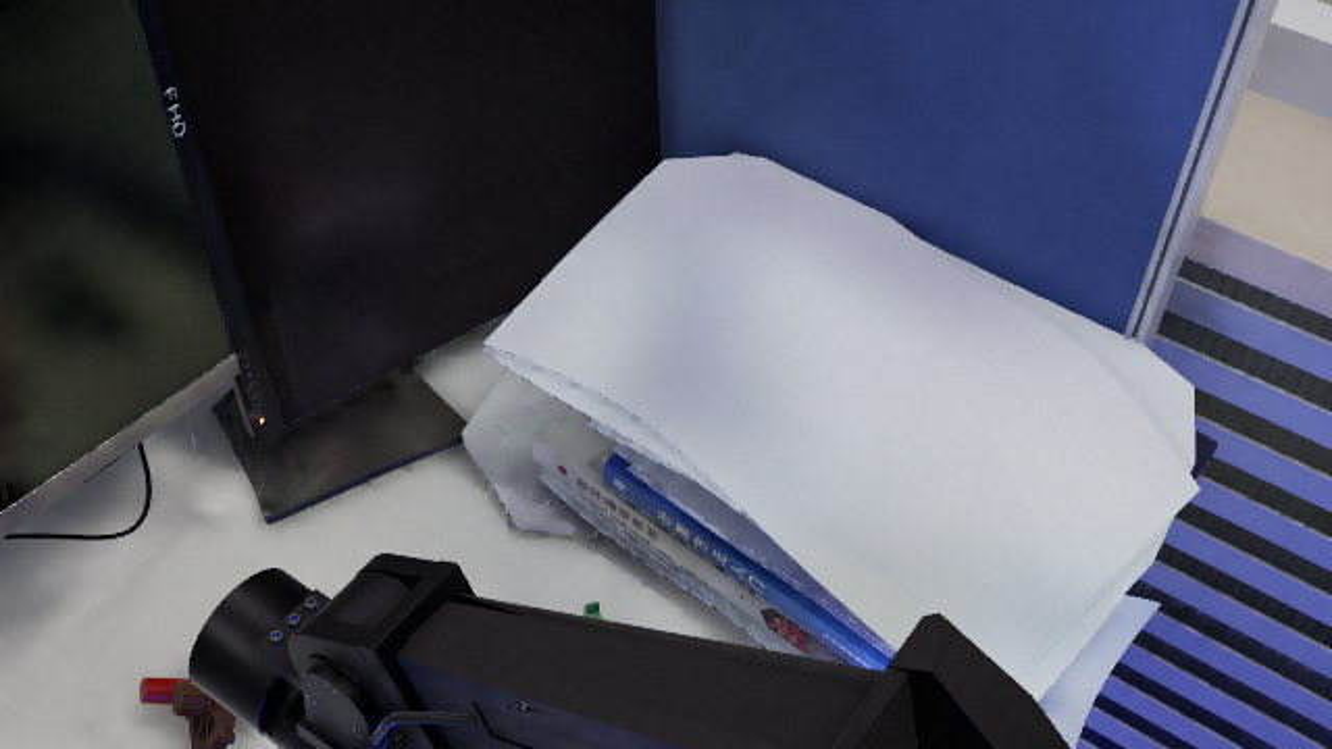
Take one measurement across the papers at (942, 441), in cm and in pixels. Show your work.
Physical size ≈ 40.1 cm
Endpoints: (617, 206), (1136, 582)
Size in the image = sqrt((1136 - 617)^2 + (582 - 206)^2) = 641 px
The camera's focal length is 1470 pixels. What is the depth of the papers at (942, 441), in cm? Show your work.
Distance = focal length * physical size / size in the image = 1470 * 40.1 / 641 = 92.0 cm
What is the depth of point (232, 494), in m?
0.963
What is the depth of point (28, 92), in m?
0.665
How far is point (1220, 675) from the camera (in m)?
1.108
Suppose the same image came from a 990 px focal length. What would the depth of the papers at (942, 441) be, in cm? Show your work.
Distance = focal length * physical size / size in the image = 990 * 40.1 / 641 = 61.9 cm
